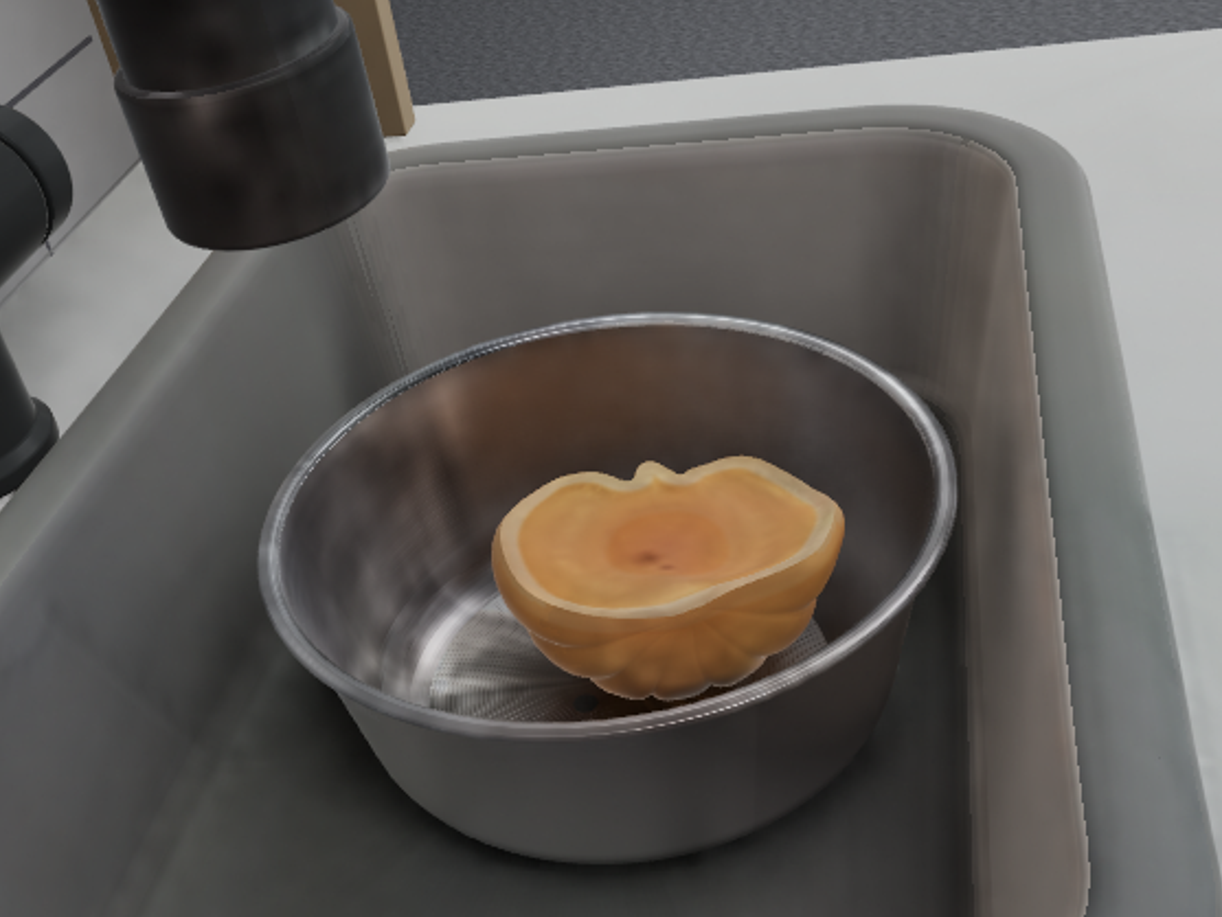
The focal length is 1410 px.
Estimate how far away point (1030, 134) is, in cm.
27.8
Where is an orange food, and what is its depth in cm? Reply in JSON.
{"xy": [643, 551], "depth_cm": 25.2}
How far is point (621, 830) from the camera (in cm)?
22.4
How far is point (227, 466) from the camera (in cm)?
29.1
